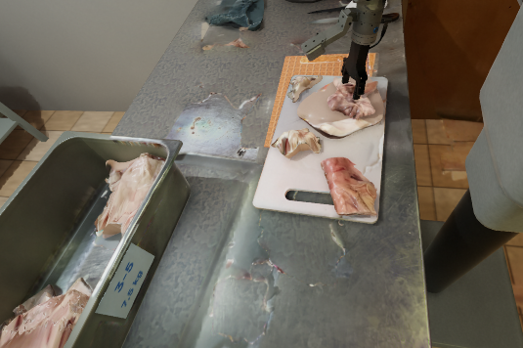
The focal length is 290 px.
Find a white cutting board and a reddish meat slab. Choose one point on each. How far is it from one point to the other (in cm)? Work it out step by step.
White cutting board: pixel (270, 189), depth ≈ 70.0 cm
Reddish meat slab: pixel (343, 181), depth ≈ 65.9 cm
Gap in the image plane ≈ 17.0 cm
Depth gap = 70.0 - 65.9 = 4.1 cm
Straight-line distance = √(gap in the image plane² + depth gap²) = √(17.0² + 4.1²) = 17.5 cm
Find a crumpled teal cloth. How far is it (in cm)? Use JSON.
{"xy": [247, 7], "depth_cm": 118.2}
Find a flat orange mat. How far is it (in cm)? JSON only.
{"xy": [290, 67], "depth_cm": 96.3}
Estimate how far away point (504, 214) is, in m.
0.496
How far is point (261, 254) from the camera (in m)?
0.623
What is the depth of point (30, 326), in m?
0.544
